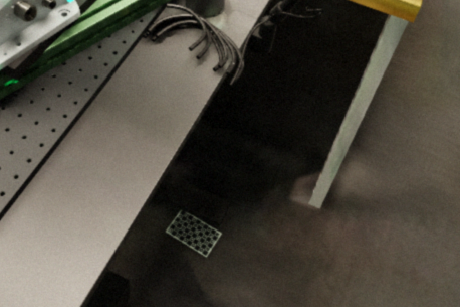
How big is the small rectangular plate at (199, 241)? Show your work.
Real size ≈ 12.1 cm
Edge pixels: (173, 220), (214, 245)
Size in pixels = √((214 − 173)² + (245 − 220)²) = 48 px
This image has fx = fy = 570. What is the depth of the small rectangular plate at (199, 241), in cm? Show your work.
Distance = focal length × real size / size in pixels = 570 × 12.1 / 48 = 143.7 cm
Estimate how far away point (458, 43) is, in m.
2.007
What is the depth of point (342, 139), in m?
1.296
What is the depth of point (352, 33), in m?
1.992
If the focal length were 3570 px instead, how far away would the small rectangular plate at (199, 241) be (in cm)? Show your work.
Distance = focal length × real size / size in pixels = 3570 × 12.1 / 48 = 899.9 cm
